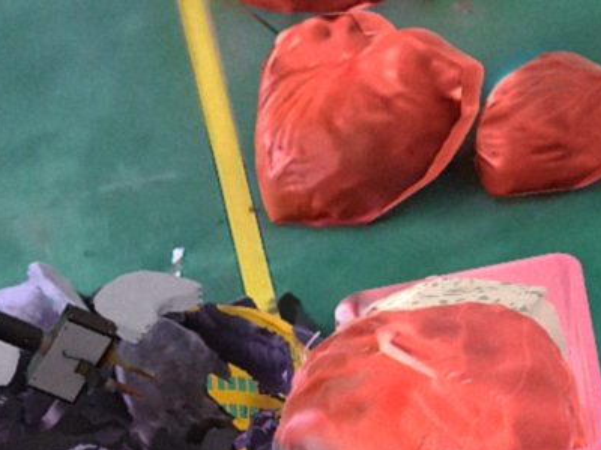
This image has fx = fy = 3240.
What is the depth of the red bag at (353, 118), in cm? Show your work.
True size ≈ 40.4 cm
Edges: (256, 114), (471, 123)
Size in pixels = √((471 - 256)² + (123 - 114)²) = 215 px
Depth = focal length × true size / size in pixels = 3240 × 40.4 / 215 = 608.8 cm
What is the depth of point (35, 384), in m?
5.01
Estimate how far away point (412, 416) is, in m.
4.37
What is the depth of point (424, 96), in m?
5.91
